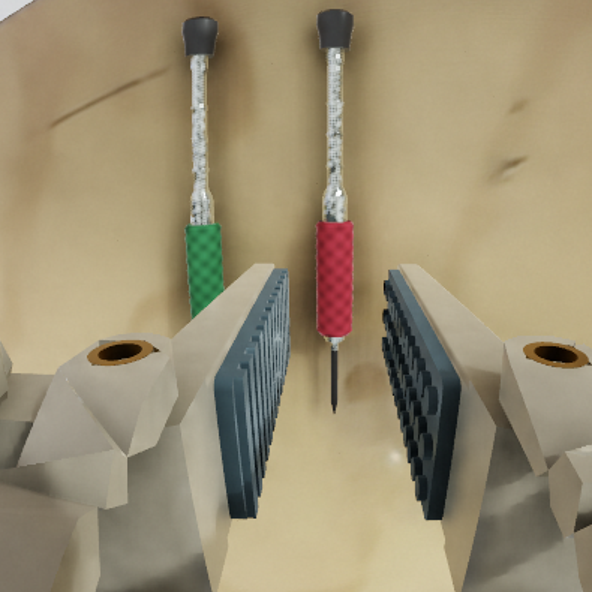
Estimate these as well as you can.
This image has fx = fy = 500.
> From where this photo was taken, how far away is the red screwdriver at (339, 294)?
Roughly 12.5 cm from the viewpoint.
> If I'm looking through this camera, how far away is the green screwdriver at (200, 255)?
It's roughly 12.5 cm from the lens.
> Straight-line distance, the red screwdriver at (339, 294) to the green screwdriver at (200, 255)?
3.7 cm
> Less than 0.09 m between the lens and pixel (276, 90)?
no
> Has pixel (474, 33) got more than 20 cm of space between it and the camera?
no
